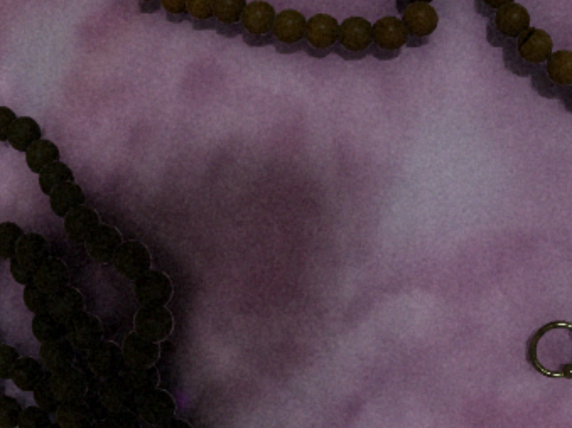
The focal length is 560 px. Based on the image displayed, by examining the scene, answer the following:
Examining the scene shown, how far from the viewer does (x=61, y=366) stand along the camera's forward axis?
11.9 centimetres

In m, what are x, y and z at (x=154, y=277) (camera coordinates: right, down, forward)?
(-0.028, 0.013, 0.117)

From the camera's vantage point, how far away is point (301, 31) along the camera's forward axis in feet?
0.368

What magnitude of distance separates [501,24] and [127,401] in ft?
0.369

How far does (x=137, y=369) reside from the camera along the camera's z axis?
4.67 inches

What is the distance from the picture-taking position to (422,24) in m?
0.105

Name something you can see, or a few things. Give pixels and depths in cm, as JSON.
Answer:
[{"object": "small gold ring", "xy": [569, 371], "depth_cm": 10.2}]

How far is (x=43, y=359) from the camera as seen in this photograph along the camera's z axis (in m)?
0.118

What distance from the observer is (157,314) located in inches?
4.53

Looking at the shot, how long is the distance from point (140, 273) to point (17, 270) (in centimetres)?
3.3

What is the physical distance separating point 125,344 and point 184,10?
7.4cm

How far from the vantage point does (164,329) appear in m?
0.115

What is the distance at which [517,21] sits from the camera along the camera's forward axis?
0.100 metres

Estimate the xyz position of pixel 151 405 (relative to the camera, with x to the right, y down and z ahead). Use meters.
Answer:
(-0.030, 0.041, 0.116)
